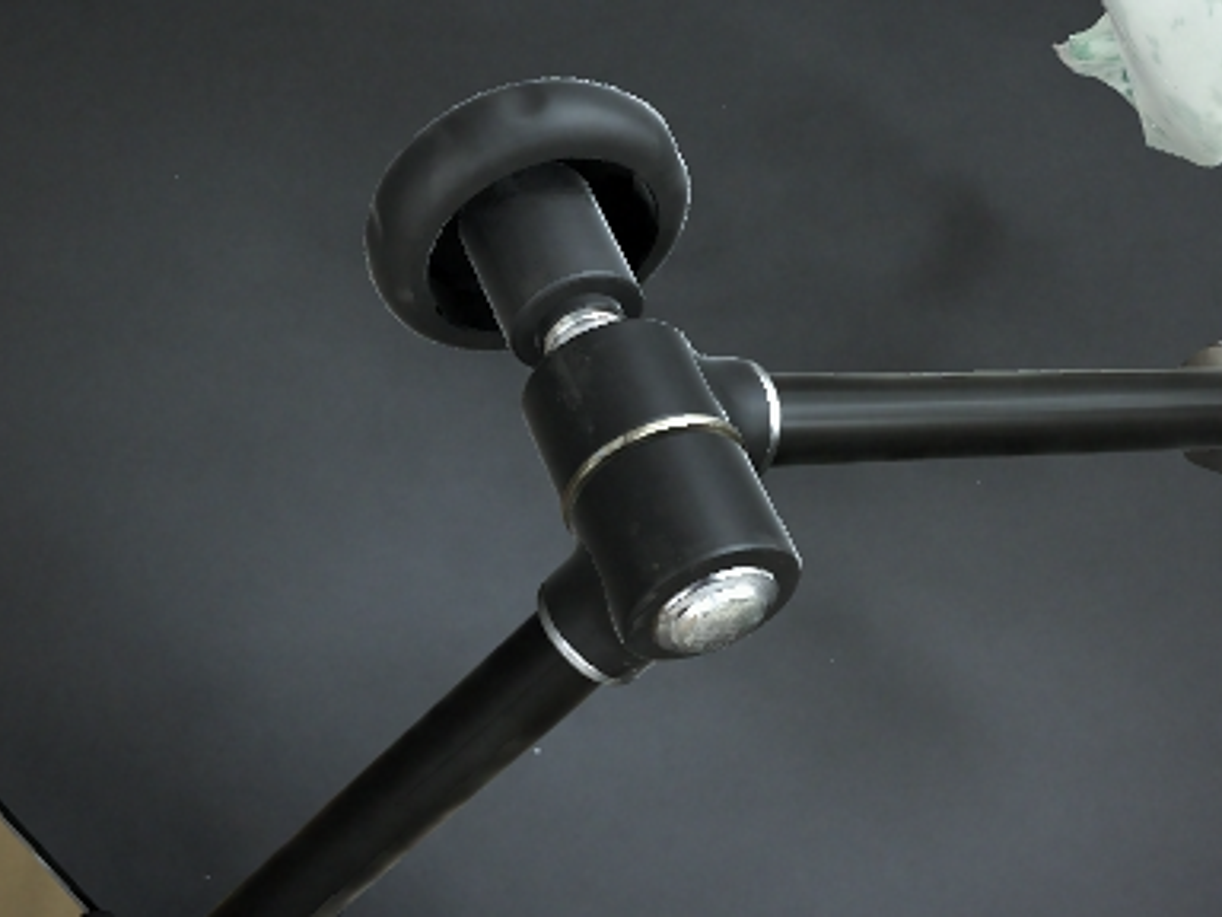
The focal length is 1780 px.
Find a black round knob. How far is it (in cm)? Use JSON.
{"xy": [466, 262], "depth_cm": 40.2}
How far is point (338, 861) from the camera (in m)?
0.382
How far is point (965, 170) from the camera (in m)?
0.665
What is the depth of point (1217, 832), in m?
0.563
